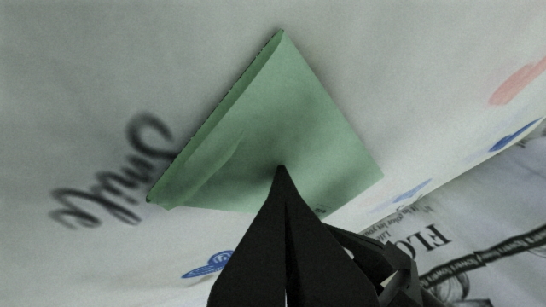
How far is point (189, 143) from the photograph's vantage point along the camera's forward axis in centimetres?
8.2

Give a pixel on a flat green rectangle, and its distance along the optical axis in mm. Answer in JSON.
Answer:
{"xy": [251, 150], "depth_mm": 92}

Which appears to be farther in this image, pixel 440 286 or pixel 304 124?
pixel 440 286

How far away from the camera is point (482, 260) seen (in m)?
0.336

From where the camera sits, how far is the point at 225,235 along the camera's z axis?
0.580ft

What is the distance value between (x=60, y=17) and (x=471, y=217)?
0.626m

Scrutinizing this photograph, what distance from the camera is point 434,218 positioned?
39.7 centimetres

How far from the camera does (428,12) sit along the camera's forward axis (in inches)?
3.24

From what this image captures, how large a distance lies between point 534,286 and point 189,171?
0.592m

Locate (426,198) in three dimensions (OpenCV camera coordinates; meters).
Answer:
(0.387, 0.113, 0.427)

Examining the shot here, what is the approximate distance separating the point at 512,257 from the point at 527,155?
0.714 feet

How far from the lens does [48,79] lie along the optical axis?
0.052 meters

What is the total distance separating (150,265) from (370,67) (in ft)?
0.787

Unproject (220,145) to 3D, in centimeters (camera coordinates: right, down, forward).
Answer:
(-2.4, -0.4, 7.9)

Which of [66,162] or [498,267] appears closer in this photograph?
[66,162]

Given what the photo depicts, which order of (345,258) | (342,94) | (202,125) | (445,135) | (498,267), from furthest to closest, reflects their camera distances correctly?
(498,267)
(445,135)
(342,94)
(202,125)
(345,258)

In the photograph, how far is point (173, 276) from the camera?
0.204 meters

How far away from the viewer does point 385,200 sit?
33.0cm
